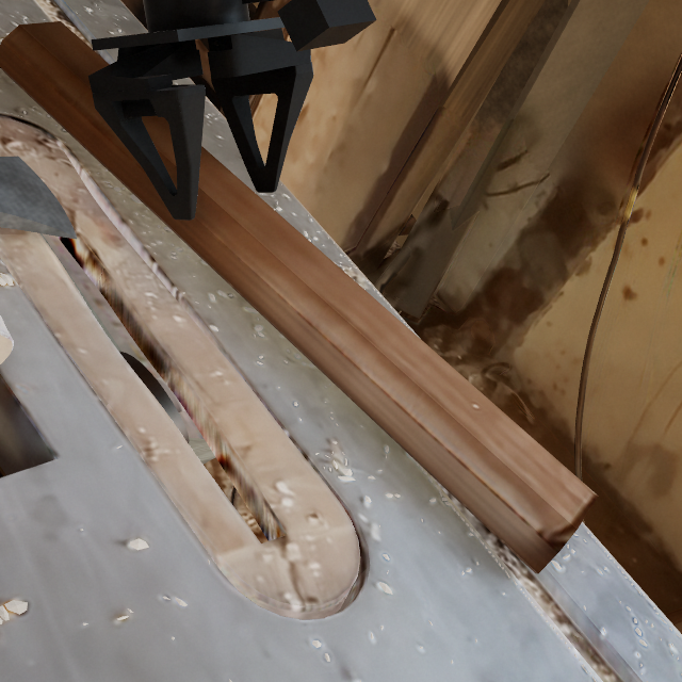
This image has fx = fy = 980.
Input: Is the spot at pixel (389, 321) farther from the camera than the spot at pixel (325, 573), or is it the other way around?
Output: spot at pixel (389, 321)
Input: Is the spot at pixel (303, 13) farther from the camera than the spot at pixel (9, 157), or is it the other way around?
Output: spot at pixel (9, 157)
Input: Say whether the grey slot cutting machine at pixel (163, 343) is located less than 70 centimeters from the camera that shot this.
Output: Yes.
Input: Say the depth of the wooden handle blank at pixel (507, 472). Answer in cm.
Output: 51.1
Input: Tell me how far into the scene the spot at pixel (127, 137) sits, measured from the camera. Answer in cm.
Output: 53.5
Input: How far from the grey slot cutting machine at pixel (163, 343) is the wooden handle blank at pixel (507, 472)? Answer in cm.
Output: 19.4
